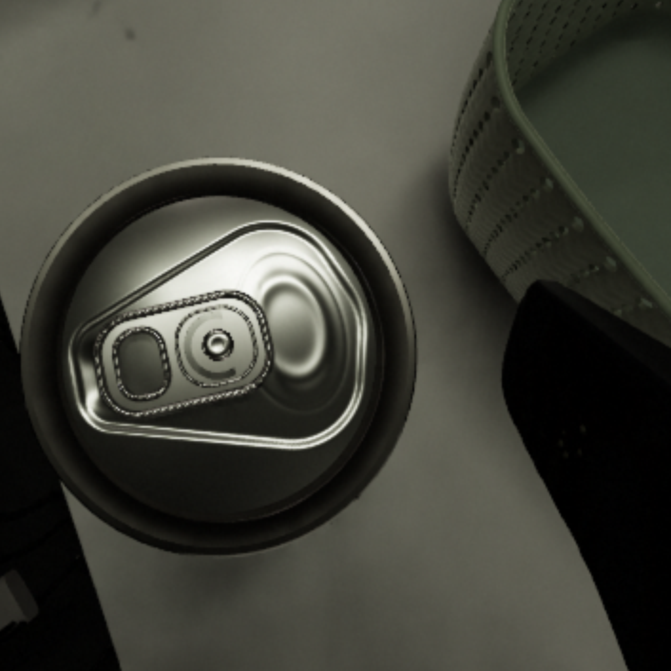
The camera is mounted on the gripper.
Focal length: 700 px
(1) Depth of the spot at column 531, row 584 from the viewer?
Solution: 24.5 centimeters.
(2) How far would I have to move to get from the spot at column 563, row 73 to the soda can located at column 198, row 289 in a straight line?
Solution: 21.6 centimeters.
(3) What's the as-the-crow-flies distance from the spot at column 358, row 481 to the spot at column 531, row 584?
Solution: 17.2 centimeters.
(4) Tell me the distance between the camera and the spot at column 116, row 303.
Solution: 9.6 centimeters.
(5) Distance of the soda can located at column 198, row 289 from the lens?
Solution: 9.7 centimeters.
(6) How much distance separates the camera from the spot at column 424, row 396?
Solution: 24.7 centimeters.
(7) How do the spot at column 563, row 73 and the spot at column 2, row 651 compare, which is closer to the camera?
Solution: The spot at column 563, row 73.
